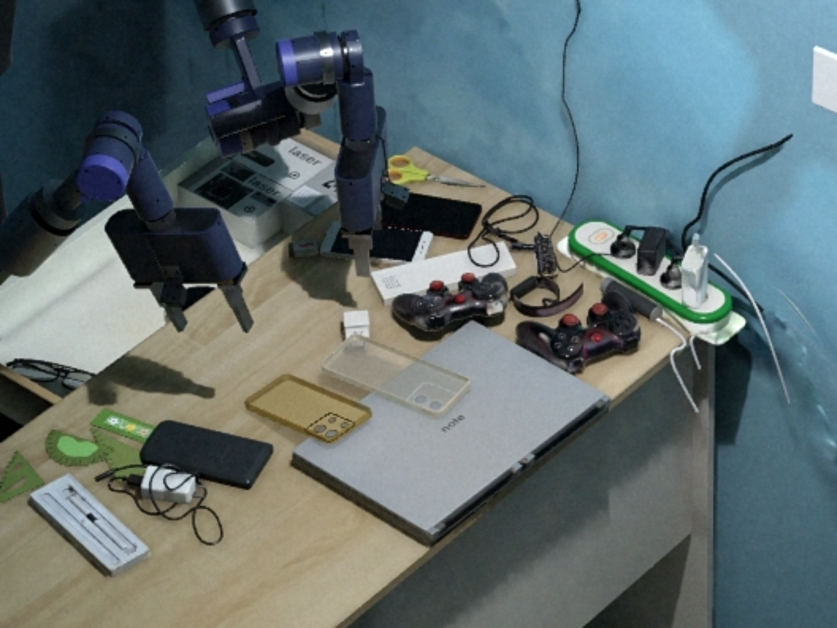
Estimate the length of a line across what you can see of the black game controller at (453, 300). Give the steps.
Real size ≈ 15.1 cm
Edge pixels: (396, 315), (508, 287)
Size in pixels = √((508 − 396)² + (315 − 287)²) = 115 px
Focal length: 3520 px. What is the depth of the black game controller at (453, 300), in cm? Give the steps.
Distance from the camera = focal length × real size / size in pixels = 3520 × 15.1 / 115 = 462.2 cm
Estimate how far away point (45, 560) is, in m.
4.303
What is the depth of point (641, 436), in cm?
468.3
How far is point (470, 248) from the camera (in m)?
4.703
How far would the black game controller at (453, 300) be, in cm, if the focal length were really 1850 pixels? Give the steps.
Distance from the camera = focal length × real size / size in pixels = 1850 × 15.1 / 115 = 242.9 cm
